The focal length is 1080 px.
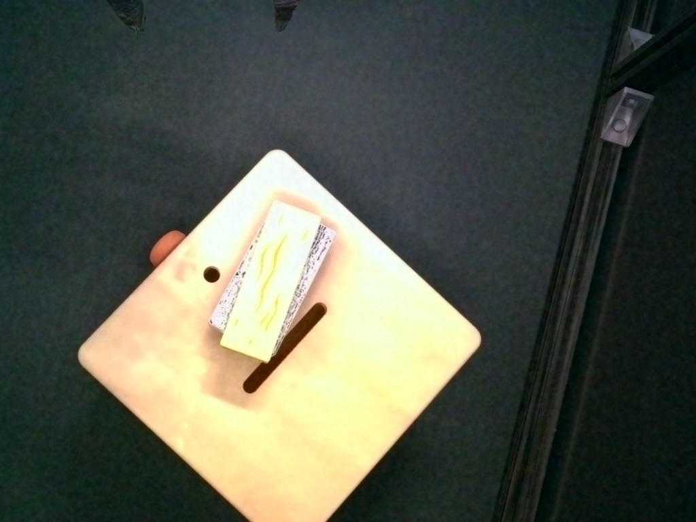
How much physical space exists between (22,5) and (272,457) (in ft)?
1.06

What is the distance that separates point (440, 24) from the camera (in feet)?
2.30

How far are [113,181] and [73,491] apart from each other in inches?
7.33

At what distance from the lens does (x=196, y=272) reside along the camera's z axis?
1.802 feet

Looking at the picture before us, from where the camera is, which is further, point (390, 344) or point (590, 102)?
point (590, 102)

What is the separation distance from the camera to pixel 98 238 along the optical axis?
653 millimetres

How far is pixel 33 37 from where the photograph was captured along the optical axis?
66.2 centimetres

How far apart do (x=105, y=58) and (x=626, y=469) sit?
0.39m

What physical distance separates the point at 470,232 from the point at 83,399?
259 mm

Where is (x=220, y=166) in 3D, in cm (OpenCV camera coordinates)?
(-7.9, -5.9, 66.9)

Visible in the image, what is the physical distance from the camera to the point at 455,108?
27.37 inches

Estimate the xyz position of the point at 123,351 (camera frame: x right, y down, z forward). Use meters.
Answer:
(-0.112, 0.045, 0.539)

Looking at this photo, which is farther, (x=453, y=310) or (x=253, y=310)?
(x=453, y=310)

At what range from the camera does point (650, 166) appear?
2.119ft

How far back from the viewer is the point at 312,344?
553 mm

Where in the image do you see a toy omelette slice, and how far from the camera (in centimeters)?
(254,298), 51.8 centimeters

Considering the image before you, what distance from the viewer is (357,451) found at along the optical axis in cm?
55.0

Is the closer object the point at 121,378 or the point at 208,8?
the point at 121,378
